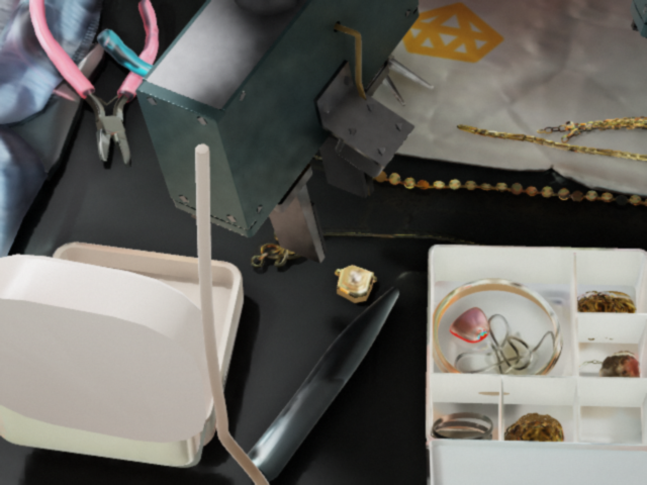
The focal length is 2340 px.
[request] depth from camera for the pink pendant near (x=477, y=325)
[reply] 1.180 meters
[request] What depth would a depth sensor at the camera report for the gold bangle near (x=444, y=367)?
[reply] 1.161 meters
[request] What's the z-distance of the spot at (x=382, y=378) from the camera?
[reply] 1.174 meters
